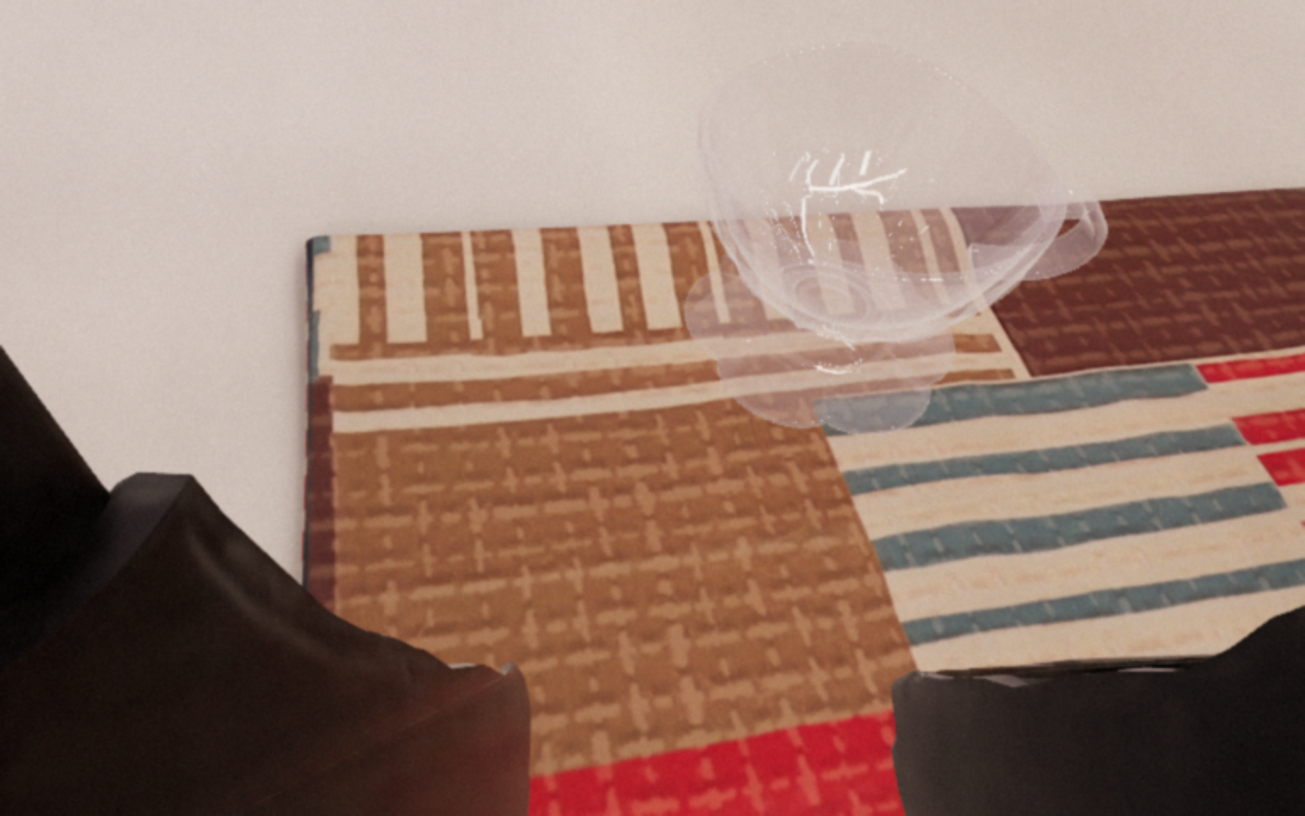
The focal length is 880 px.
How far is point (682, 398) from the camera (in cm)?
29.6
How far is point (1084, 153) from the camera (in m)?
0.41
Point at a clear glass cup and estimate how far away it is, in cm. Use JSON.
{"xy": [874, 203], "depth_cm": 31.1}
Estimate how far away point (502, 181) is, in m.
0.35
